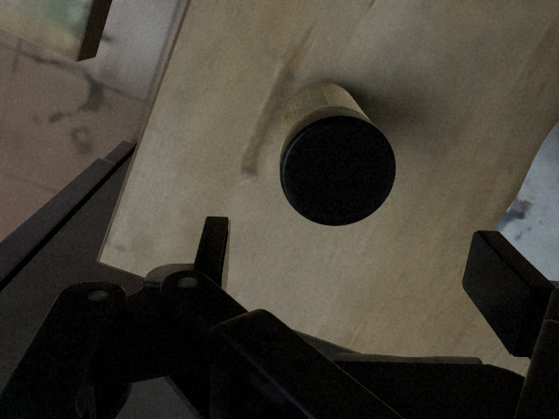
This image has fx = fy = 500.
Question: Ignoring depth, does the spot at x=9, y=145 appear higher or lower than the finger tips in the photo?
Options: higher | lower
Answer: higher

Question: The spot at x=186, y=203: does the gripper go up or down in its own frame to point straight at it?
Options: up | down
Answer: down

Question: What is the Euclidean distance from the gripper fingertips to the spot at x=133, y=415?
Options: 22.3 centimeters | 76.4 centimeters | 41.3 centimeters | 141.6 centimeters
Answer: 41.3 centimeters

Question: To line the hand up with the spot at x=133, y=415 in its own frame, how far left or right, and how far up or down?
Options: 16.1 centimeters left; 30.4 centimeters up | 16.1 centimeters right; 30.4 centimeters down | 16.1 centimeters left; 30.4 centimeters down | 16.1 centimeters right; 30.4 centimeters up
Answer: 16.1 centimeters left; 30.4 centimeters down

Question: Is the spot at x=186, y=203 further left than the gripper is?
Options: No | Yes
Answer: Yes

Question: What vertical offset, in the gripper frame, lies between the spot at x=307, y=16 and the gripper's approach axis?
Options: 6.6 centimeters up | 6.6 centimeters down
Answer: 6.6 centimeters up

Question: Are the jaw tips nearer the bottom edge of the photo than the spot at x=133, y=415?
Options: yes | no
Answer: no

